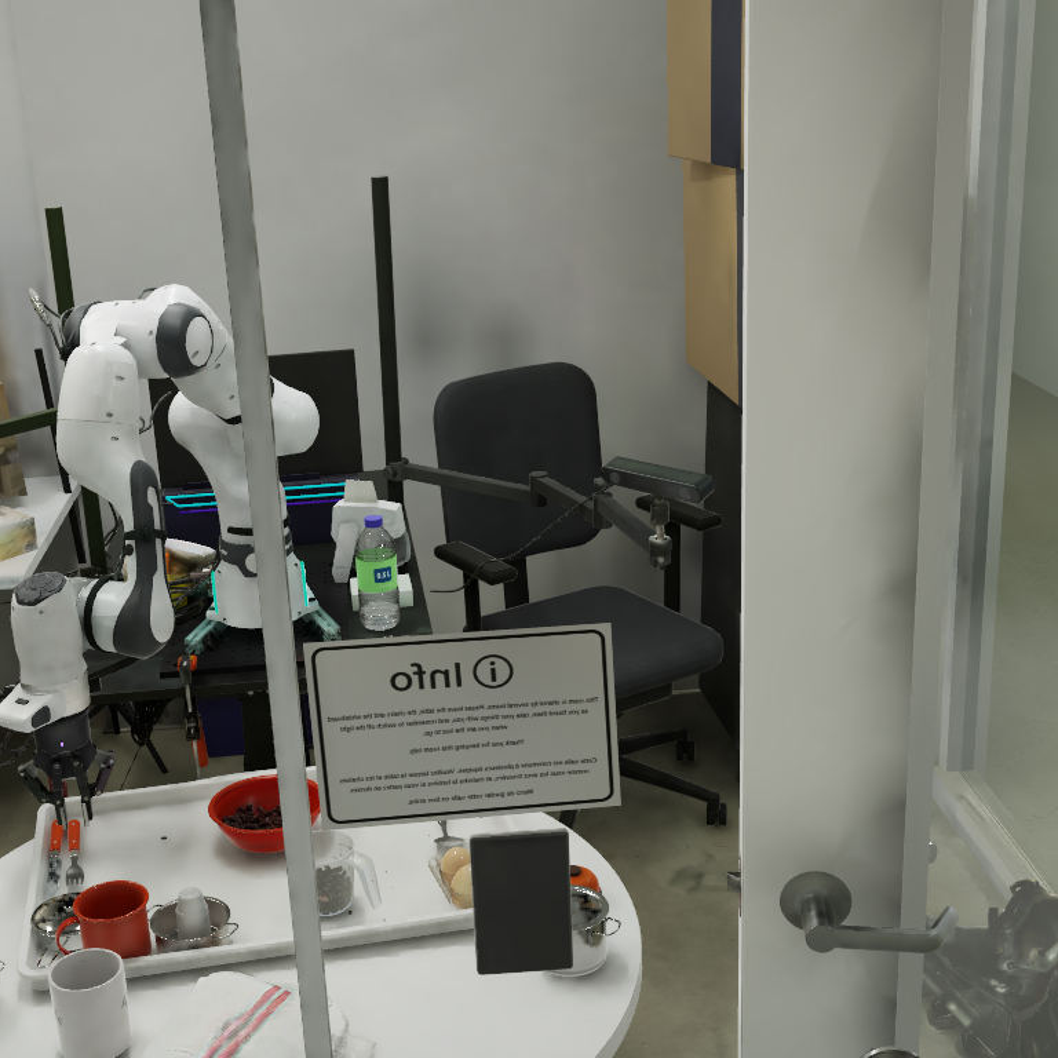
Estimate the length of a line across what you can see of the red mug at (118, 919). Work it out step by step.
Physical span: about 9.7 cm
Edges: (66, 919), (148, 919)
Apparent span = 148 - 66 = 82 px
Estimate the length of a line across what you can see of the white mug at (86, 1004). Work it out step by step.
Physical span: about 8.0 cm
Edges: (53, 1009), (128, 999)
Apparent span = sqrt((128 - 53)^2 + (1009 - 999)^2) = 76 px
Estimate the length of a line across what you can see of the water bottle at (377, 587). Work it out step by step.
Physical span: about 19.4 cm
Edges: (372, 515), (380, 630)
Apparent span = sqrt((380 - 372)^2 + (630 - 515)^2) = 115 px
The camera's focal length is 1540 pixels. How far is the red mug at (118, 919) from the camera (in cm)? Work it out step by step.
Distance = focal length * physical span / apparent span = 1540 * 9.7 / 82 = 182.2 cm
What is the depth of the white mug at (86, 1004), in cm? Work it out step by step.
Distance = focal length * physical span / apparent span = 1540 * 8.0 / 76 = 162.1 cm
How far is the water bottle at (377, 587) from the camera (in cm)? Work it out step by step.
Distance = focal length * physical span / apparent span = 1540 * 19.4 / 115 = 259.8 cm
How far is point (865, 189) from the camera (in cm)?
122.3
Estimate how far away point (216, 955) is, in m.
1.84
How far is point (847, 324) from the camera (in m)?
1.26
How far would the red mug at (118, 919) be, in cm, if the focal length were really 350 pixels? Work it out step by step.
Distance = focal length * physical span / apparent span = 350 * 9.7 / 82 = 41.4 cm
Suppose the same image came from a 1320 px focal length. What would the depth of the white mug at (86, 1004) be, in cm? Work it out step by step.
Distance = focal length * physical span / apparent span = 1320 * 8.0 / 76 = 138.9 cm
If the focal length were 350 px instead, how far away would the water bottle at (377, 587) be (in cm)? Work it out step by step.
Distance = focal length * physical span / apparent span = 350 * 19.4 / 115 = 59.0 cm
